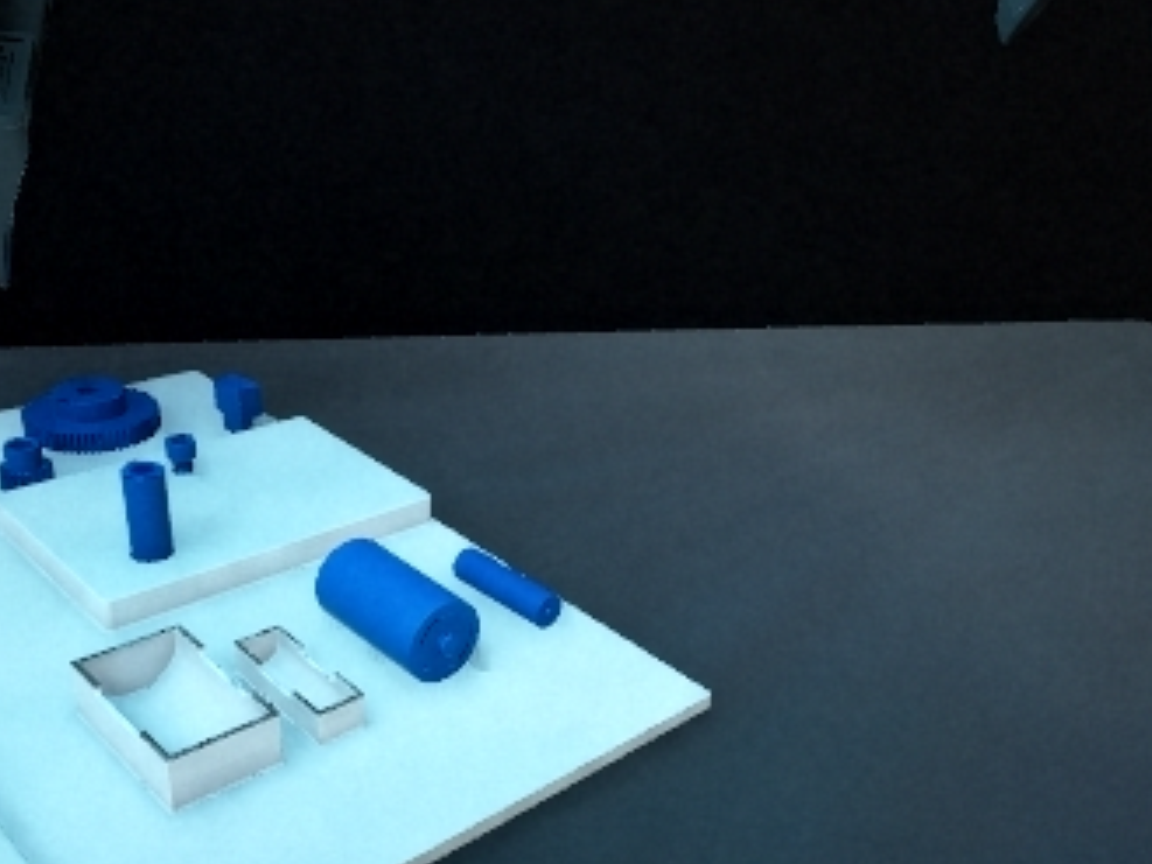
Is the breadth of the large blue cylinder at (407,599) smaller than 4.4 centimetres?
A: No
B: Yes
B
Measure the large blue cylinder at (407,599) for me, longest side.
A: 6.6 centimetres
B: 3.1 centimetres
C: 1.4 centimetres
A
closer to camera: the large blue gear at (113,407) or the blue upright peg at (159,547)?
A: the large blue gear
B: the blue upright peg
B
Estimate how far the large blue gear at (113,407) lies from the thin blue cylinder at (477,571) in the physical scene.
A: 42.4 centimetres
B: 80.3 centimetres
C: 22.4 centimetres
C
